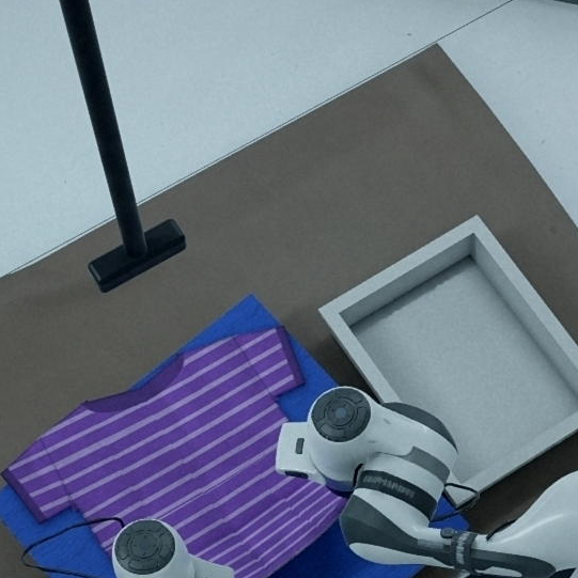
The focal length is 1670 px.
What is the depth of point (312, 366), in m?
2.477
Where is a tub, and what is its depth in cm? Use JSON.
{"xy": [485, 318], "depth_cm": 261.0}
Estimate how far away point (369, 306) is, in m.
2.585
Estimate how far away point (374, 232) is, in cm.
267.0
